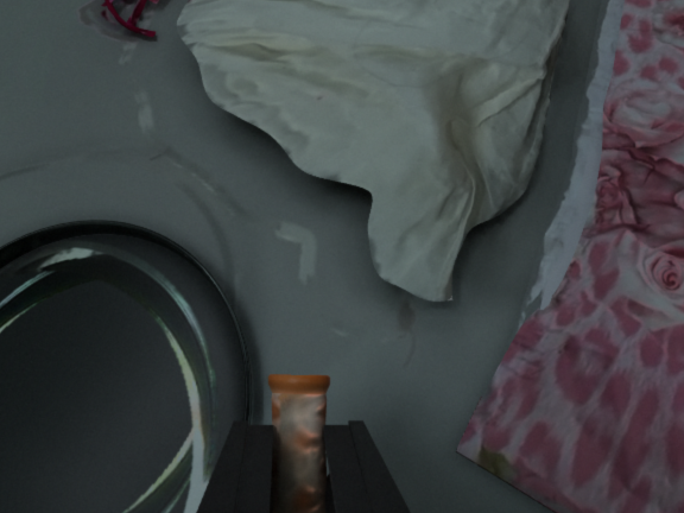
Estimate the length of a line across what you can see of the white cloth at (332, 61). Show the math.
Actual size ~ 21.4 cm
Edge pixels: (177, 30), (548, 105)
Size in the image = sqrt((548 - 177)**2 + (105 - 30)**2) = 379 px
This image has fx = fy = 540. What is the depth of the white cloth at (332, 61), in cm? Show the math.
Depth = focal length * actual size / size in the image = 540 * 21.4 / 379 = 30.5 cm
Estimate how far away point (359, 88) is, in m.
0.28
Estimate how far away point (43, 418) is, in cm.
27.4
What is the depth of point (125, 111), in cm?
34.6
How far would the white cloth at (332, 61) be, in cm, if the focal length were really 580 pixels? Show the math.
Depth = focal length * actual size / size in the image = 580 * 21.4 / 379 = 32.7 cm
